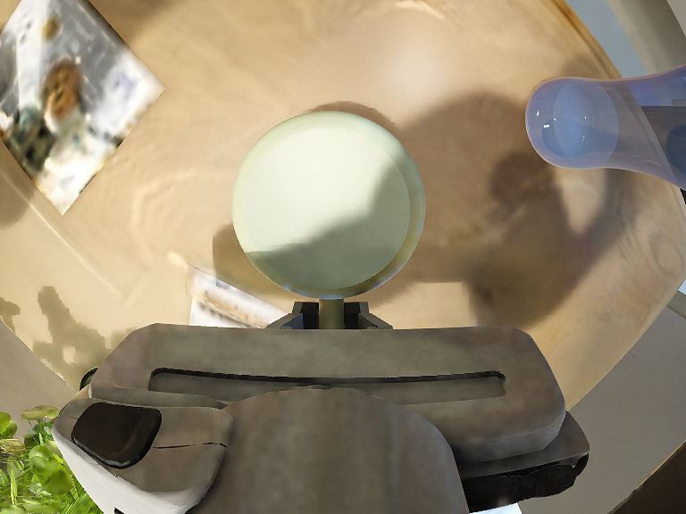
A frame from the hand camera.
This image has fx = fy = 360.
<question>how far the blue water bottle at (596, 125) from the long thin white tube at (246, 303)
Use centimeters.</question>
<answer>About 28.0 centimetres.</answer>
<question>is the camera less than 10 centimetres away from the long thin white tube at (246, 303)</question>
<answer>No.</answer>
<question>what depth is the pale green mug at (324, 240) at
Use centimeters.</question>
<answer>About 17.8 centimetres.</answer>
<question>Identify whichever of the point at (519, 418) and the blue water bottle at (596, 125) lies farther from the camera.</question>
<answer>The blue water bottle at (596, 125).</answer>
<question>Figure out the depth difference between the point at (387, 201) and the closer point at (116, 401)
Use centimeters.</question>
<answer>About 7.2 centimetres.</answer>
